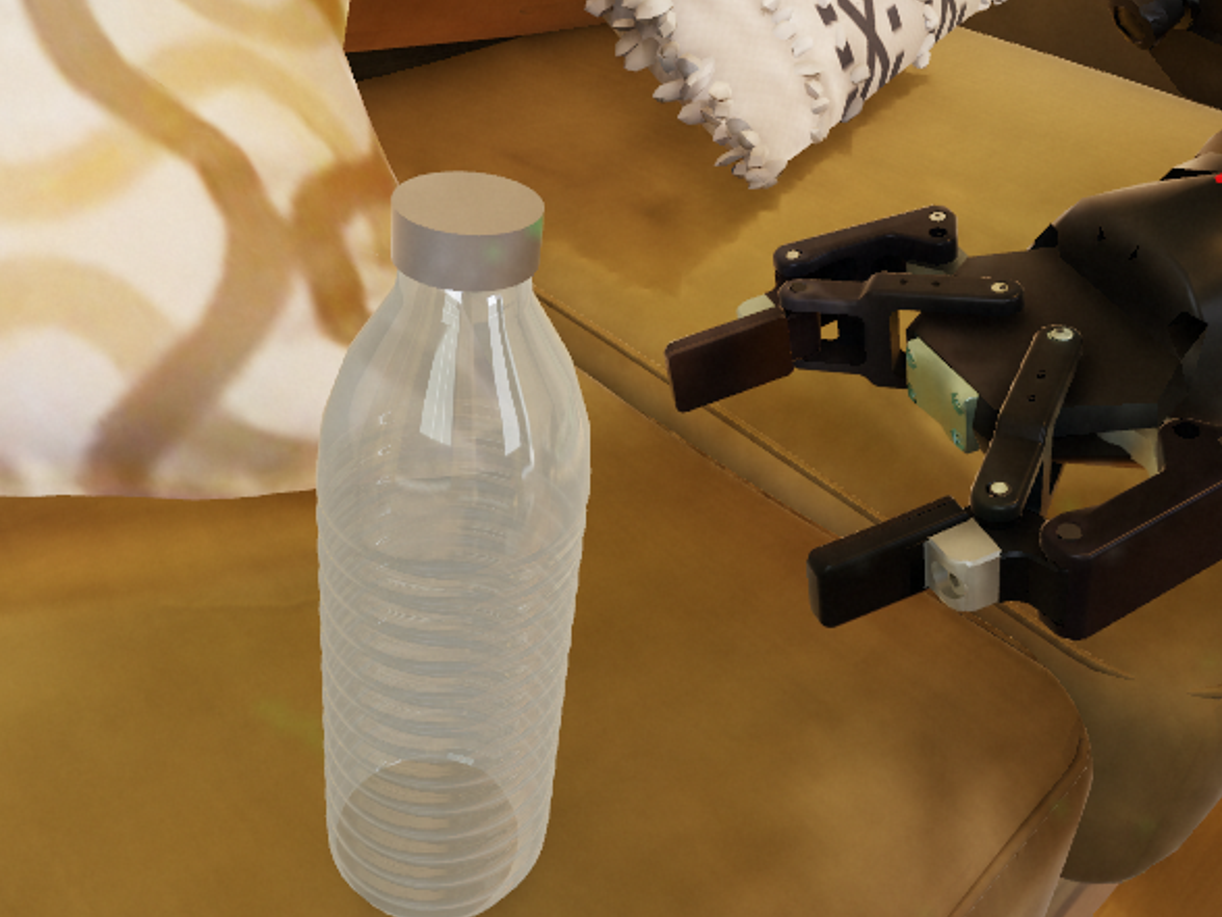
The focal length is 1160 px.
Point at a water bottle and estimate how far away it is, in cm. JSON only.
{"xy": [435, 412], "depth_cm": 22.4}
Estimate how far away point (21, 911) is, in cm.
28.4
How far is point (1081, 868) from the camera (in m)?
0.465
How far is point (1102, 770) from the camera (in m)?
0.438
